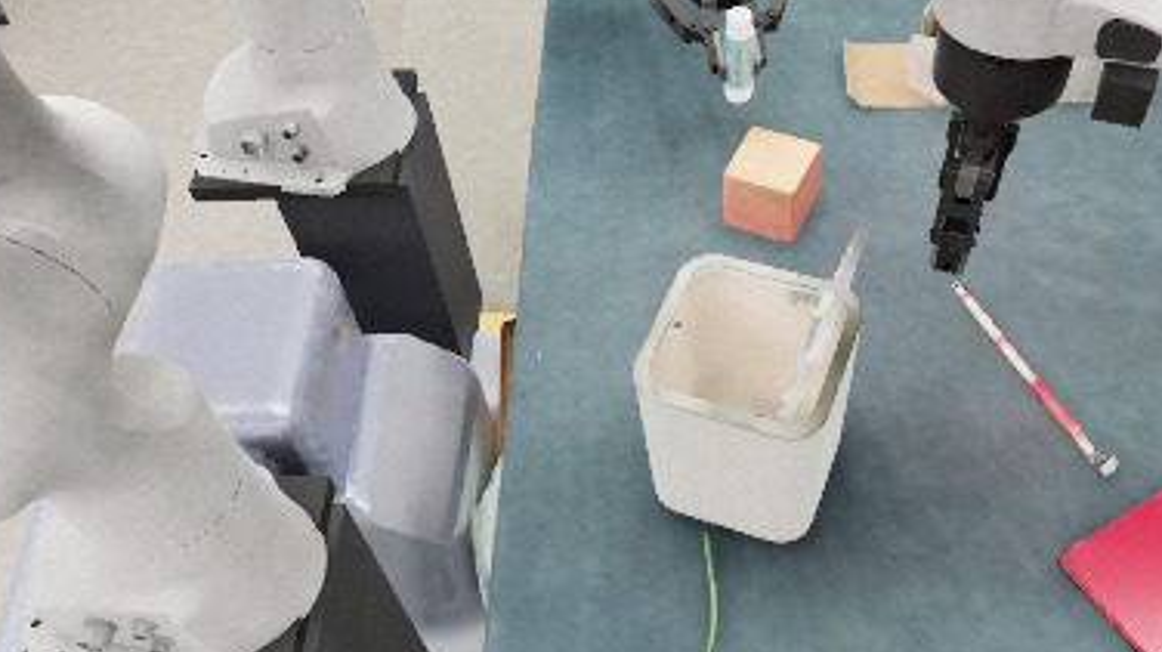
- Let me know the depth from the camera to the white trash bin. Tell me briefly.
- About 88.5 cm from the camera.
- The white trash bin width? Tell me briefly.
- 15.1 cm
